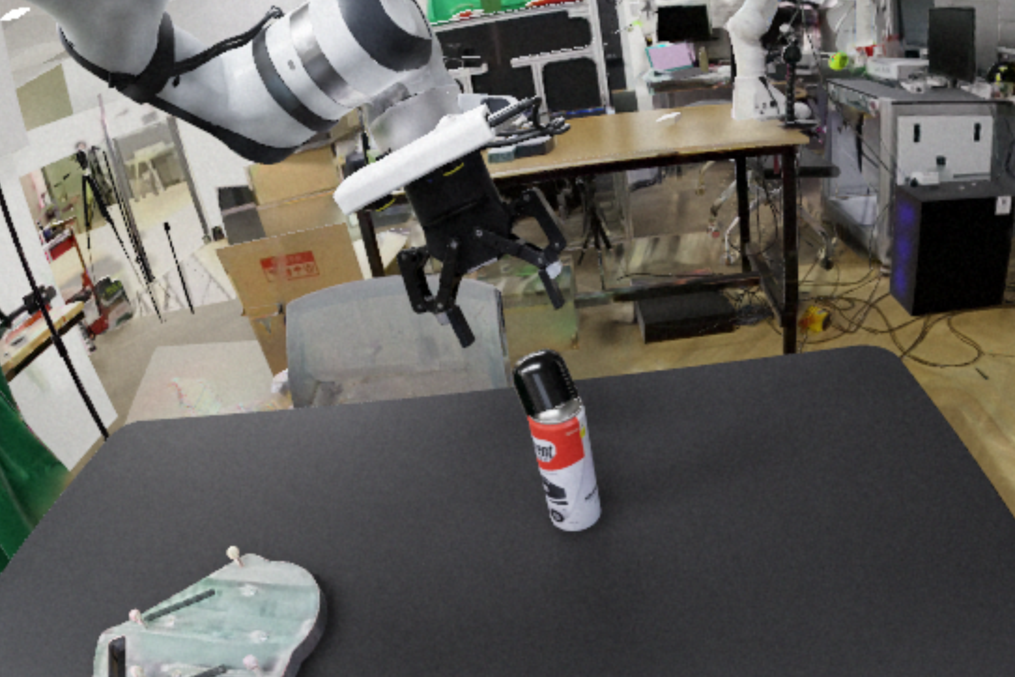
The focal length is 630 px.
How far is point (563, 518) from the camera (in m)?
0.609
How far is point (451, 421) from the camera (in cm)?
82.3
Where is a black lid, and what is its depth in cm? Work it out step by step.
Position in the image: (543, 369)
Opposite edges: (531, 353), (553, 407)
Size in pixels = sqrt((553 - 531)**2 + (407 - 353)**2) = 58 px
Actual size ~ 5.1 cm
Distance = focal length * actual size / size in pixels = 630 * 5.1 / 58 = 55.4 cm
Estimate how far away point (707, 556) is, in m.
0.564
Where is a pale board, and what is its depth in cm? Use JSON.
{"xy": [223, 621], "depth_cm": 51.7}
